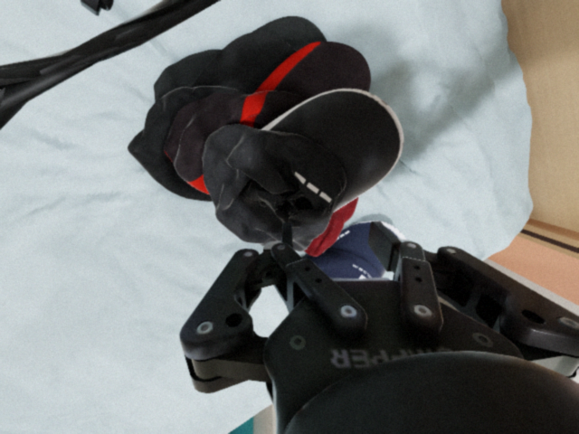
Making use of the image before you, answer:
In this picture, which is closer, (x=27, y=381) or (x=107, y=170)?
(x=107, y=170)

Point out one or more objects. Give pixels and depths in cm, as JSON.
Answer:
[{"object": "black cap", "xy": [240, 162], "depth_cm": 21.1}]

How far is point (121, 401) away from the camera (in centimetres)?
46.9

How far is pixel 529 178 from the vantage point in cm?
43.2

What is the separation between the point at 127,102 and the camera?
0.295 m

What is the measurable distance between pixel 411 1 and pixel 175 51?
0.325 m

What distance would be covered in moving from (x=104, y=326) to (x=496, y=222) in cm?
83.9

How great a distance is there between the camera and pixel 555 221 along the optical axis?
451 millimetres

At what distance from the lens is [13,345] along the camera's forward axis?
39.0cm

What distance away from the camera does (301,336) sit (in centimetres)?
6.9

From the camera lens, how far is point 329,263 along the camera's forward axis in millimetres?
369

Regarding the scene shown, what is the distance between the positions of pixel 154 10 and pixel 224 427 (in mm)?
813

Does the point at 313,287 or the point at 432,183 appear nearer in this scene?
the point at 313,287

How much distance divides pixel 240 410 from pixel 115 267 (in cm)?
49.5

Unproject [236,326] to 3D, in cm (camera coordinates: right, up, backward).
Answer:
(-1.8, -3.8, -7.1)

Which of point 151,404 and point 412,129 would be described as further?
point 151,404

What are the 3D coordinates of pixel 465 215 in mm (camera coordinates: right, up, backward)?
(369, 3, -431)

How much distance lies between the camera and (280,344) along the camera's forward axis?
6.7cm
